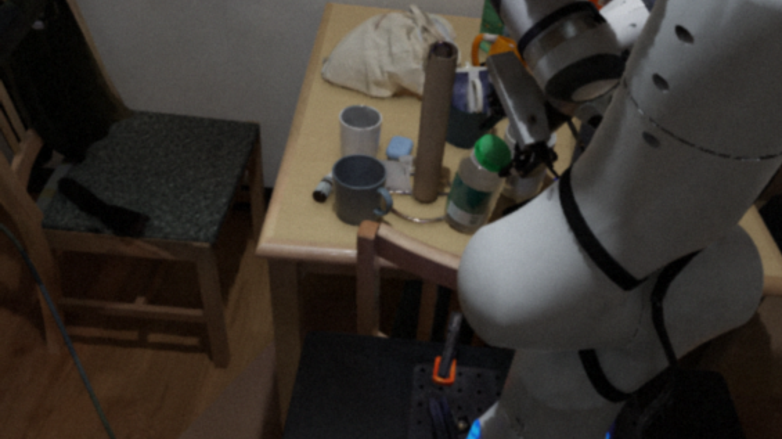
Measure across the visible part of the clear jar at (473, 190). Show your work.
Physical size ≈ 7.6 cm
Edges: (452, 182), (496, 200)
Apparent size = √((496 − 452)² + (200 − 182)²) = 48 px
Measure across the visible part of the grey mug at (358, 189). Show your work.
Physical size ≈ 8.2 cm
Edges: (333, 192), (384, 186)
Apparent size = √((384 − 333)² + (192 − 186)²) = 51 px
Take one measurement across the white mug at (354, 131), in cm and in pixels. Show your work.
Physical size ≈ 7.3 cm
Edges: (339, 131), (380, 131)
Apparent size = 380 − 339 = 41 px
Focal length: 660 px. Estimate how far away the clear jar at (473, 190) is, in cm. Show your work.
Depth = focal length × physical size ÷ apparent size = 660 × 7.6 ÷ 48 = 104.5 cm
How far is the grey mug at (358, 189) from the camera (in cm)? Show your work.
Depth = focal length × physical size ÷ apparent size = 660 × 8.2 ÷ 51 = 106.1 cm
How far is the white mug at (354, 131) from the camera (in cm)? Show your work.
Depth = focal length × physical size ÷ apparent size = 660 × 7.3 ÷ 41 = 117.5 cm
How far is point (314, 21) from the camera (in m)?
1.770
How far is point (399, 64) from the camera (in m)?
1.369
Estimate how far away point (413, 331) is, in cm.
134.2
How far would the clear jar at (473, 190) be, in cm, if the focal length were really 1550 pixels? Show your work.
Depth = focal length × physical size ÷ apparent size = 1550 × 7.6 ÷ 48 = 245.4 cm
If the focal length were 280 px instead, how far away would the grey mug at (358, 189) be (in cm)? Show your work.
Depth = focal length × physical size ÷ apparent size = 280 × 8.2 ÷ 51 = 45.0 cm
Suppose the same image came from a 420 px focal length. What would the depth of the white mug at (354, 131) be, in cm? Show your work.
Depth = focal length × physical size ÷ apparent size = 420 × 7.3 ÷ 41 = 74.8 cm
